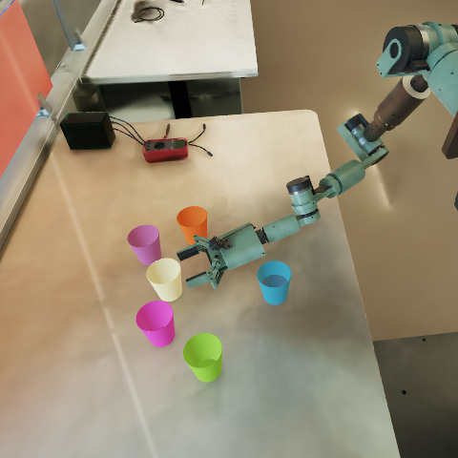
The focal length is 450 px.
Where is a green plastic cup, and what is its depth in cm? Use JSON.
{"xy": [199, 357], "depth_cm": 95.9}
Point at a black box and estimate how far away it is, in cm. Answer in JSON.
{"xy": [96, 134], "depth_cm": 148.0}
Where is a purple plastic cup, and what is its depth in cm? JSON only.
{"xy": [151, 253], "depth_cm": 112.3}
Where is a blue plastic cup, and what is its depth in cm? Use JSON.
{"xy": [271, 277], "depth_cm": 107.0}
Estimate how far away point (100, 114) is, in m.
1.486
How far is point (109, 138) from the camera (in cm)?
150.7
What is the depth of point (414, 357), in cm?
135.5
